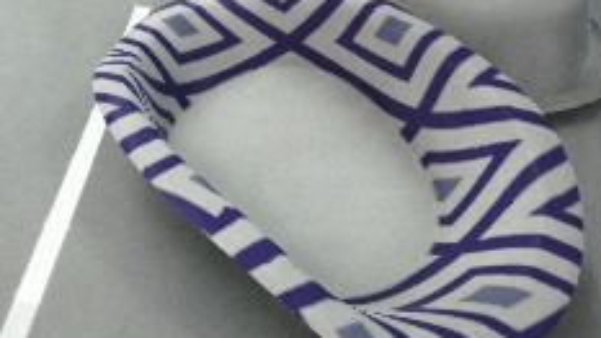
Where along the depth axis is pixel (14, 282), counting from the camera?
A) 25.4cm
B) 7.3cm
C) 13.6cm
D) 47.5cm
C
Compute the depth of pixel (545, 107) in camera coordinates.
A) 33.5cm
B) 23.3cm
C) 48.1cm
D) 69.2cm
B
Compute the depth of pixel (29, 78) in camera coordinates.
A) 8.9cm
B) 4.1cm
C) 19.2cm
C
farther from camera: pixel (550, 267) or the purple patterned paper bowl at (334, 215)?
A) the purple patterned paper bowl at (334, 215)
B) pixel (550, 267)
A
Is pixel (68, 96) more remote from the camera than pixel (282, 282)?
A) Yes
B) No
A
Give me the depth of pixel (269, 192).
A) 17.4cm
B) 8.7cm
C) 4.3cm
A
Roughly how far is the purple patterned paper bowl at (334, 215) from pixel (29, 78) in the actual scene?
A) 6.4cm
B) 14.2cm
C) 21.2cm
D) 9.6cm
B
